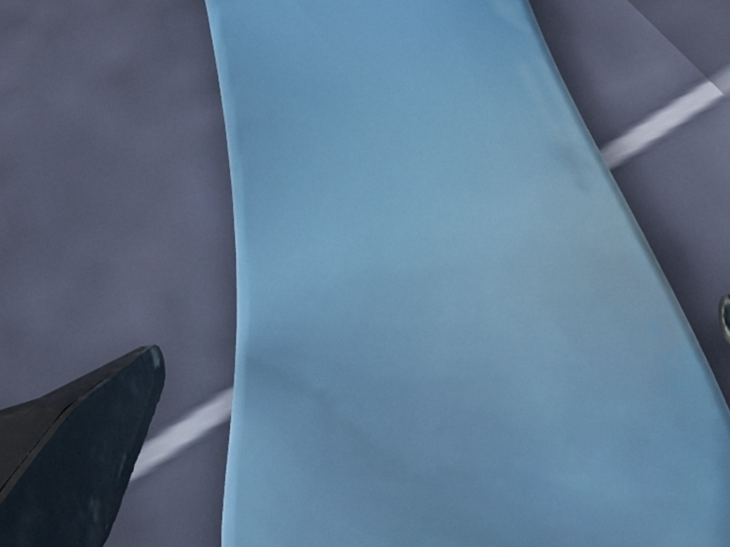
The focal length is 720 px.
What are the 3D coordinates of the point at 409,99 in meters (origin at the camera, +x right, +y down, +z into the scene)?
(0.010, -0.037, 0.153)

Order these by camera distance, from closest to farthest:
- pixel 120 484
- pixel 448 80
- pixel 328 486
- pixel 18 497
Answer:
pixel 18 497, pixel 120 484, pixel 328 486, pixel 448 80

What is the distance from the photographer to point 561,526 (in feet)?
0.399

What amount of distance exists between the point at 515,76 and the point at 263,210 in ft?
0.200

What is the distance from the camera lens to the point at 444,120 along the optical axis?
15.1cm

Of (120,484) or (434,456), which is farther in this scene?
(434,456)

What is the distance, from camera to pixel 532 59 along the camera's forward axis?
0.154 meters

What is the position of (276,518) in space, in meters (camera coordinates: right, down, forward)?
(-0.015, 0.043, 0.125)

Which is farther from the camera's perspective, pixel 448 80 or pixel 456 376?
pixel 448 80

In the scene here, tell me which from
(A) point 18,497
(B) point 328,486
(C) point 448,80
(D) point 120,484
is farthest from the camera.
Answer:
(C) point 448,80

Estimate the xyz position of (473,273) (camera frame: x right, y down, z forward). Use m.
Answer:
(0.021, 0.000, 0.138)

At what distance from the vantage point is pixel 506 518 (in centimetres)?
12.3

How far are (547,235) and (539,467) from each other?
4.4 cm

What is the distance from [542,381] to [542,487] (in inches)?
0.74

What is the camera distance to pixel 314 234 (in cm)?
14.3

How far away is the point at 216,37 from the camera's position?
0.165 metres

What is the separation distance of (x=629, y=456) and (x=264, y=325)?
0.231 ft

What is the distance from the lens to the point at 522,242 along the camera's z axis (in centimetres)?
14.0

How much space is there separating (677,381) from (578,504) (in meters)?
0.029

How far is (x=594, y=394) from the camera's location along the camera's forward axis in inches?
5.07

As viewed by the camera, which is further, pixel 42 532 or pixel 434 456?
pixel 434 456

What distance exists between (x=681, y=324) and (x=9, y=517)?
0.113 m

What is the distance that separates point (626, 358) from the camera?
13.1cm
